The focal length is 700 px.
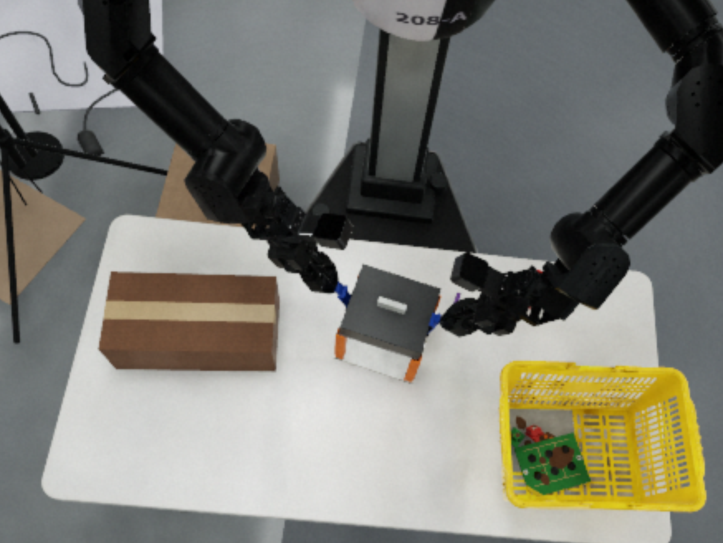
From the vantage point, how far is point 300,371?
55.65 inches

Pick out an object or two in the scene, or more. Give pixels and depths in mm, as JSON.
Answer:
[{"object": "board", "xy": [564, 470], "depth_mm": 1338}, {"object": "carton", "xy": [196, 325], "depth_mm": 1318}, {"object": "yellow basket", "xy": [677, 499], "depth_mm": 1216}]

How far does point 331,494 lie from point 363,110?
1.575 meters

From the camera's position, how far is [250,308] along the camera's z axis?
133.7cm

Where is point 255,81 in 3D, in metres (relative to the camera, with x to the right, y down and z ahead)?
(-0.375, -0.674, 2.557)

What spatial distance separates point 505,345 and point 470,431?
0.202 metres

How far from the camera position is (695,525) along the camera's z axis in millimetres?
1964

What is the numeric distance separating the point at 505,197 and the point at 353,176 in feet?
2.104

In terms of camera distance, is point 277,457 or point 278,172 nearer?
point 277,457

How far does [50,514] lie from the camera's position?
1.907 meters

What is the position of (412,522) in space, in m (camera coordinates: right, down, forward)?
(0.097, 0.473, 1.298)

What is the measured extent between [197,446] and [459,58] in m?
1.865

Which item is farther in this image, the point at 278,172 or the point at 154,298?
the point at 278,172

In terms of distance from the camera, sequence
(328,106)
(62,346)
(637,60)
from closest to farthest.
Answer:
(62,346) < (328,106) < (637,60)

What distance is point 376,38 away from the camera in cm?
267.5

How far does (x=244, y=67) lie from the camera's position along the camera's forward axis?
2583mm

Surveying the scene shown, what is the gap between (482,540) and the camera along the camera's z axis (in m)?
1.922

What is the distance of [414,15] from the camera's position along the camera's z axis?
1125 mm
